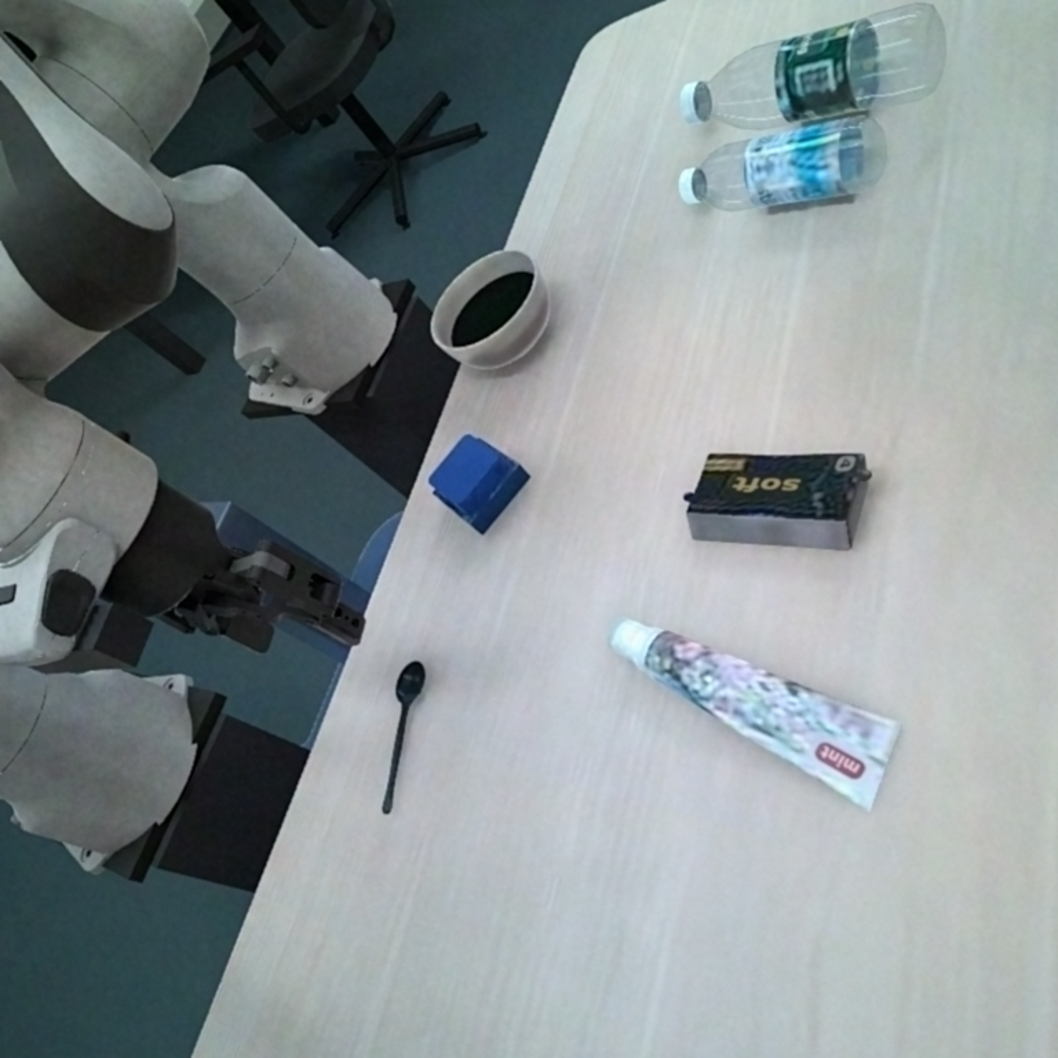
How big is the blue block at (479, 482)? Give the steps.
Actual size ≈ 7.0 cm
Edge pixels: (446, 455), (507, 505)
Size in the image = √((507 - 446)² + (505 - 455)²) = 79 px
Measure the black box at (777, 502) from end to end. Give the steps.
Actual size ≈ 11.4 cm
Edge pixels: (687, 502), (863, 502)
Size in the image = 863 - 687 = 176 px
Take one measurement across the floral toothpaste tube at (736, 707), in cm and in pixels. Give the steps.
Actual size ≈ 14.9 cm
Edge pixels: (644, 670), (885, 767)
Size in the image = √((885 - 644)² + (767 - 670)²) = 260 px
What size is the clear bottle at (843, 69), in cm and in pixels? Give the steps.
Actual size ≈ 20.9 cm
Edge pixels: (695, 107), (946, 44)
Size in the image = √((946 - 695)² + (107 - 44)²) = 259 px
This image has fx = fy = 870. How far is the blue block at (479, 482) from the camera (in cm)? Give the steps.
Depth = focal length × actual size / size in the image = 870 × 7.0 / 79 = 77.1 cm
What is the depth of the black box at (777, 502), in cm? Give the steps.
Depth = focal length × actual size / size in the image = 870 × 11.4 / 176 = 56.4 cm
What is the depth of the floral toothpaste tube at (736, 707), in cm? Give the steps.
Depth = focal length × actual size / size in the image = 870 × 14.9 / 260 = 49.9 cm
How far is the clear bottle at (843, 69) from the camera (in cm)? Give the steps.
Depth = focal length × actual size / size in the image = 870 × 20.9 / 259 = 70.2 cm
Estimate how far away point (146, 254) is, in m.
0.431
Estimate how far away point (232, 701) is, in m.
1.945
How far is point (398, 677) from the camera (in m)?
0.694
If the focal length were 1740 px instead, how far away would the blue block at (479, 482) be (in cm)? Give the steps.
Depth = focal length × actual size / size in the image = 1740 × 7.0 / 79 = 154.2 cm
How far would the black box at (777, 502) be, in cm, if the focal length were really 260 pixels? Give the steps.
Depth = focal length × actual size / size in the image = 260 × 11.4 / 176 = 16.8 cm
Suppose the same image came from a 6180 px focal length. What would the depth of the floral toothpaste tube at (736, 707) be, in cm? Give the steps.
Depth = focal length × actual size / size in the image = 6180 × 14.9 / 260 = 354.2 cm
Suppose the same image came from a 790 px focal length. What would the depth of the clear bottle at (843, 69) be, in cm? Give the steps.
Depth = focal length × actual size / size in the image = 790 × 20.9 / 259 = 63.7 cm
